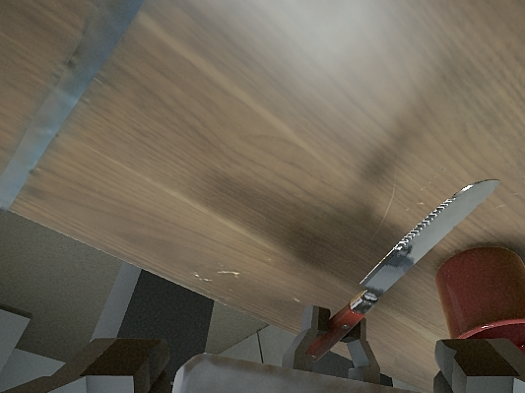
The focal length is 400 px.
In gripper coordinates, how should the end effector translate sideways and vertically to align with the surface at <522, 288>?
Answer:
In the gripper's own frame, pointing the fingers straight at the surface at <522, 288> calls for a shift of 0.177 meters to the right and 0.064 meters down.
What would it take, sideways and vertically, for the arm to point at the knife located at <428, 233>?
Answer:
You'd go 0.066 meters to the right and 0.004 meters up.
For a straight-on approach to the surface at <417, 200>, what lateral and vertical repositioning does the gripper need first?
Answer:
The move is 0.089 meters to the right and 0.008 meters up.
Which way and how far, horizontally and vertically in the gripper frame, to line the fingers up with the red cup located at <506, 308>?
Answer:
The alignment correction needed for the red cup located at <506, 308> in the gripper frame is 0.157 meters to the right and 0.075 meters down.
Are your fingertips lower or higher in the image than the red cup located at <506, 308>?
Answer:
In the image, the fingertips appear lower than the red cup located at <506, 308>.
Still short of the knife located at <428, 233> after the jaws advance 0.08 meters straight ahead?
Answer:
Yes
